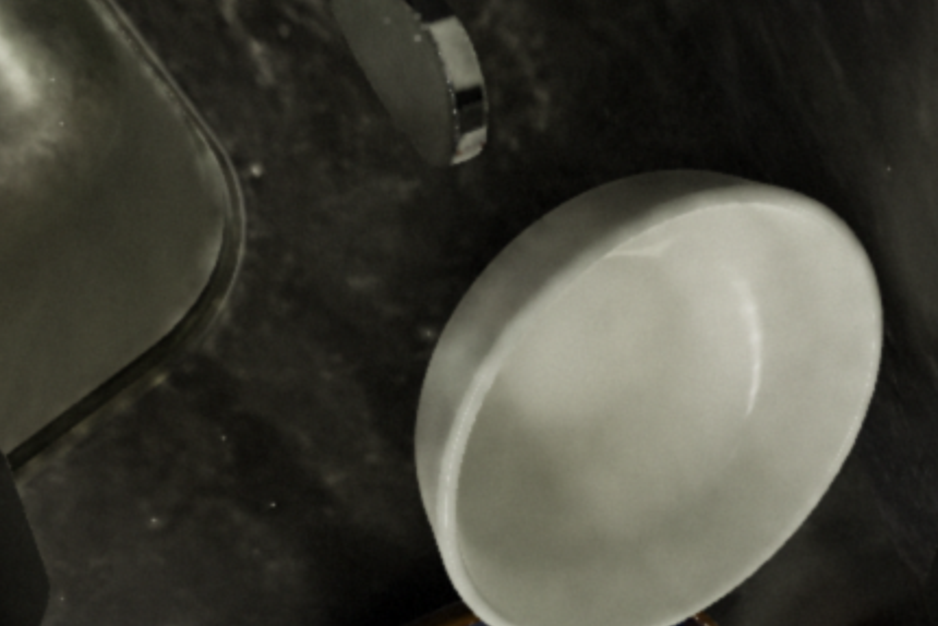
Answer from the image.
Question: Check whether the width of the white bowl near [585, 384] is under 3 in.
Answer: No

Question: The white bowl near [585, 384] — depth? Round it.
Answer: 34 cm

